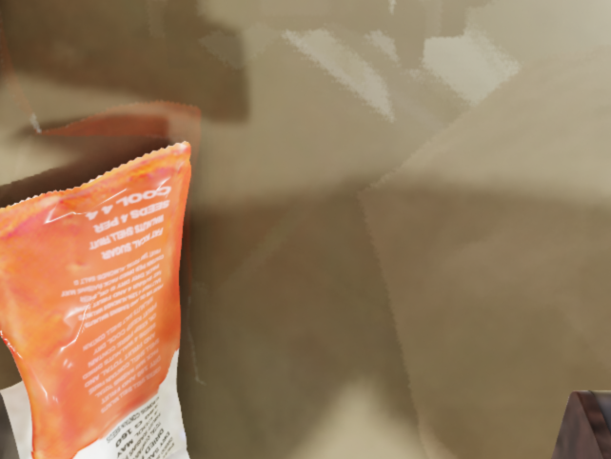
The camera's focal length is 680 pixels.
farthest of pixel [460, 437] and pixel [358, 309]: pixel [460, 437]
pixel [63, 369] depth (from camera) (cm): 15
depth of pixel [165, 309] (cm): 18
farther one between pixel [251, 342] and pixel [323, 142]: pixel [251, 342]
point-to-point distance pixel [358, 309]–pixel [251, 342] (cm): 3
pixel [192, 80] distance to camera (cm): 16
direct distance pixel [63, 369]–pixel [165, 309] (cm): 3
